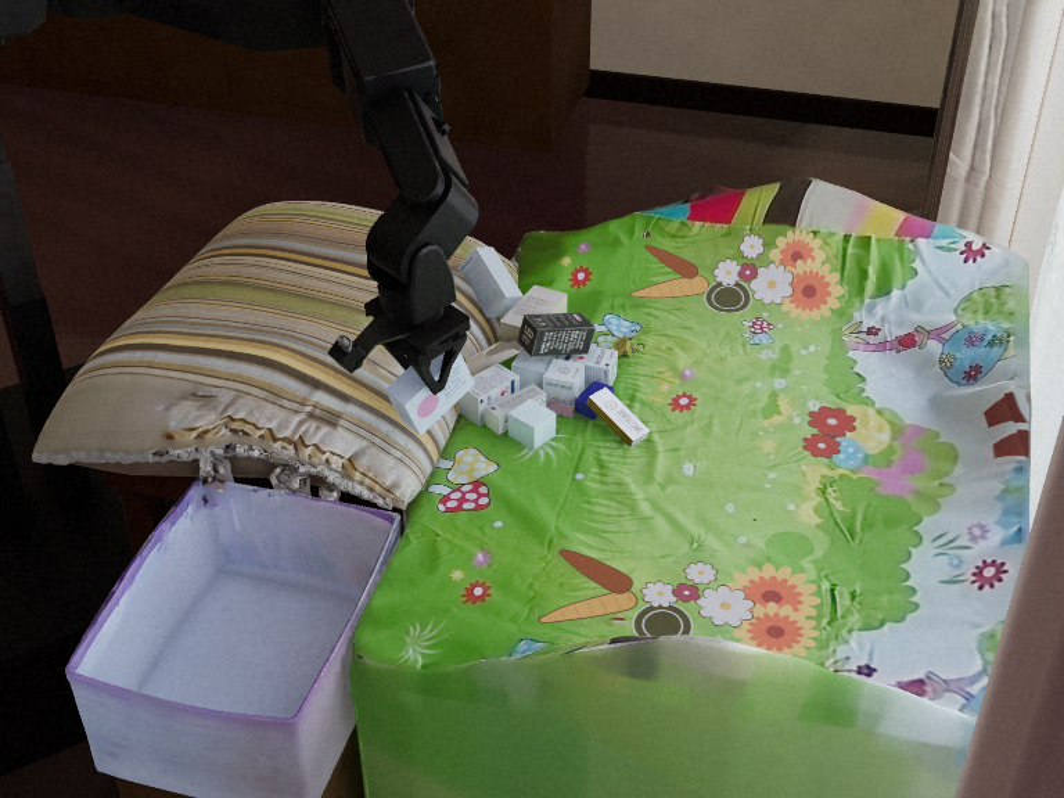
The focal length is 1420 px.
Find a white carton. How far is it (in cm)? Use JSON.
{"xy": [600, 359], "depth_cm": 174.2}
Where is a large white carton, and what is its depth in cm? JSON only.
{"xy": [409, 409], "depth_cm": 151.5}
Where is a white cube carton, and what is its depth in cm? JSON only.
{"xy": [538, 423], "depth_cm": 164.6}
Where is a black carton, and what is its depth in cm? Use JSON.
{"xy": [547, 342], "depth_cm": 170.8}
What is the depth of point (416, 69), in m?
1.452
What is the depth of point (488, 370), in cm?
171.6
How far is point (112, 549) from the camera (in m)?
2.038
